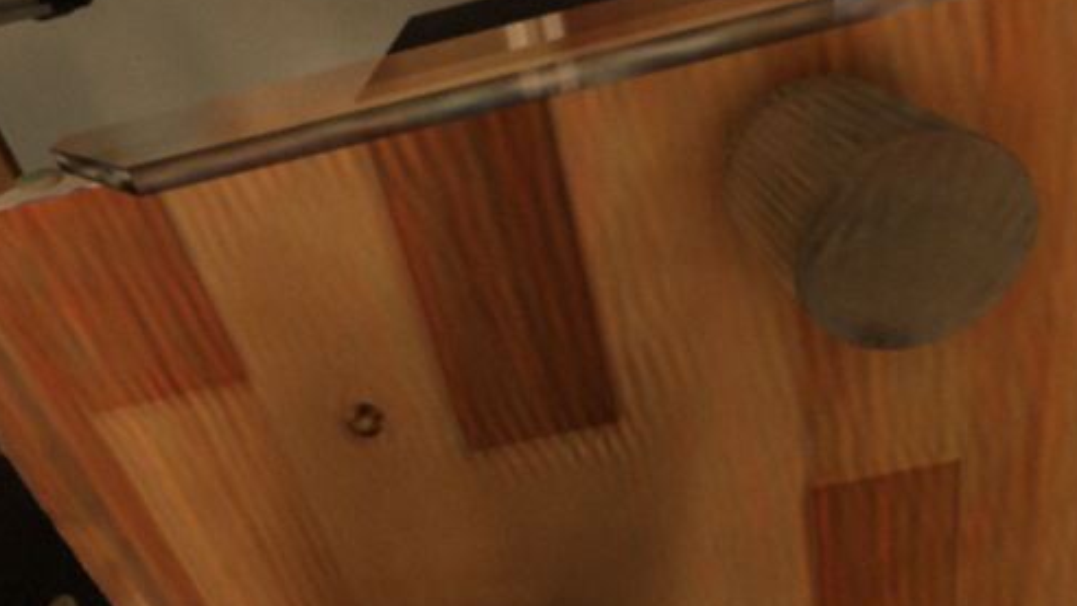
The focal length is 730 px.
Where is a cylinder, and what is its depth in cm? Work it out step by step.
Position in the image: (837, 208)
Endpoints: (820, 327), (923, 107)
Size in pixels = sqrt((923 - 820)^2 + (327 - 107)^2) = 243 px
Real size ≈ 2.8 cm
Distance from the camera = focal length * real size / size in pixels = 730 * 2.8 / 243 = 8.4 cm
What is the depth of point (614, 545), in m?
0.14
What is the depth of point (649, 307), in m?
0.12
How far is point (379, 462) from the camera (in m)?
0.13
